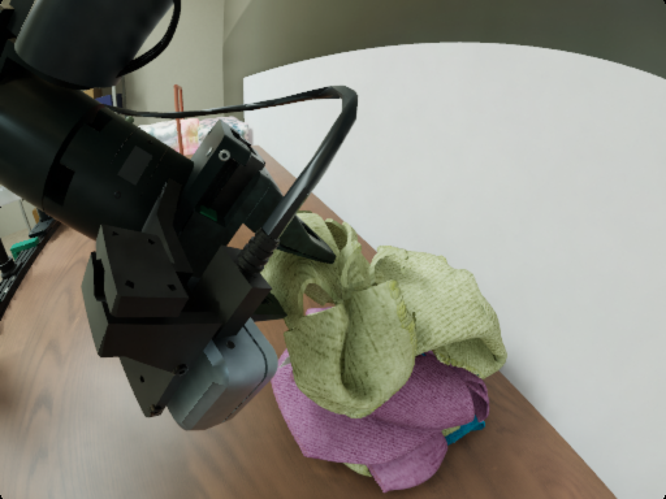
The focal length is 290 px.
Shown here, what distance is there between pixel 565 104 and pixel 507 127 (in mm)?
68

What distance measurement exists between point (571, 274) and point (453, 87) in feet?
0.775

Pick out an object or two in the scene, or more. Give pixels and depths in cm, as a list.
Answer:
- light green cloth (366, 332): 14.8 cm

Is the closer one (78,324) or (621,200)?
(621,200)

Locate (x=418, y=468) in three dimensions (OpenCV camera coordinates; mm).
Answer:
(68, 175, 174)

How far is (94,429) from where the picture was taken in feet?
0.598

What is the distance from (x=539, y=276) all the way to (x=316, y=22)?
66.9cm

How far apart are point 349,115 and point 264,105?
99mm

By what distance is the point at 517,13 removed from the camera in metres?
0.167

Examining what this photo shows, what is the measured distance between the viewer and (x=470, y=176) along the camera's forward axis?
288mm

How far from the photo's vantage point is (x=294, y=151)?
2.627 ft

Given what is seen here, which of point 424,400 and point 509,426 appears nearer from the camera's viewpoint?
point 424,400

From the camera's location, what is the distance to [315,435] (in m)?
0.197

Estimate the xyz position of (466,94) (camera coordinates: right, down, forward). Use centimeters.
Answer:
(14.7, -17.1, 25.9)

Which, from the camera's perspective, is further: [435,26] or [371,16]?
[371,16]

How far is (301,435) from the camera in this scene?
198mm

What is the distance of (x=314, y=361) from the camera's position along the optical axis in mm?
137

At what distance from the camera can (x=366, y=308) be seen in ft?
0.494
